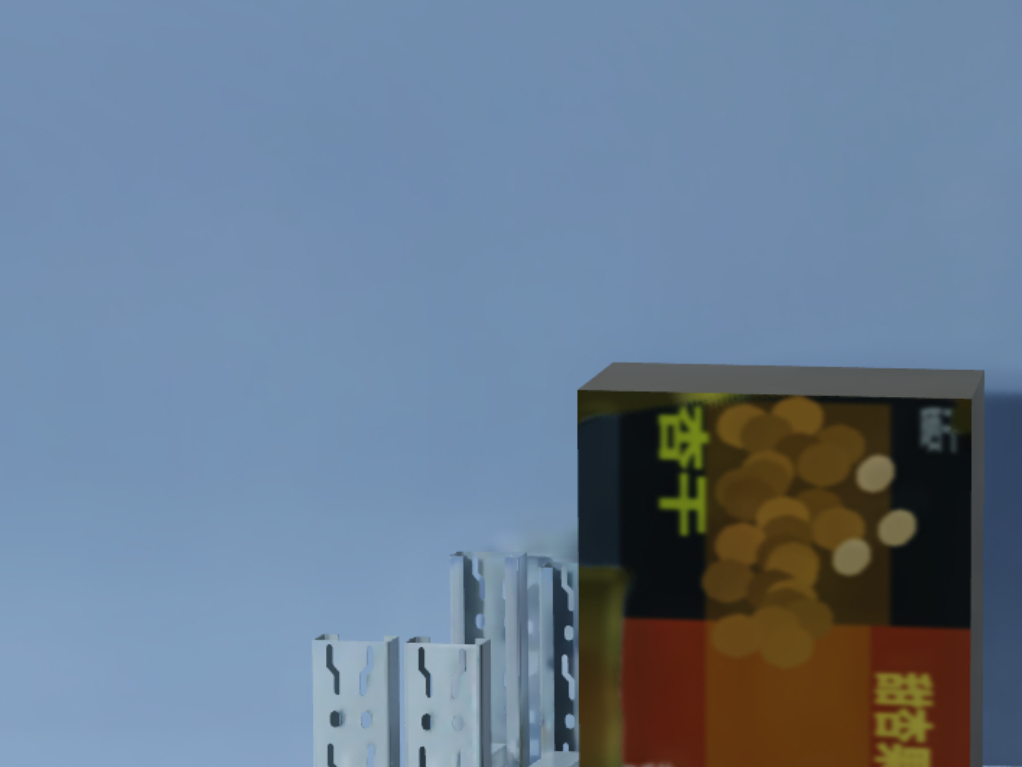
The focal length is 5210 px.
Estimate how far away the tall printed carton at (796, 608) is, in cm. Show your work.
Real size ≈ 24.4 cm
Endpoints: (578, 607), (982, 609)
Apparent size = √((982 − 578)² + (609 − 607)²) = 404 px
Distance = focal length × real size ÷ apparent size = 5210 × 24.4 ÷ 404 = 314.7 cm
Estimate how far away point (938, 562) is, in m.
3.084
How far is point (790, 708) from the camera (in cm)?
311.5
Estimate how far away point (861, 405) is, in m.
3.083
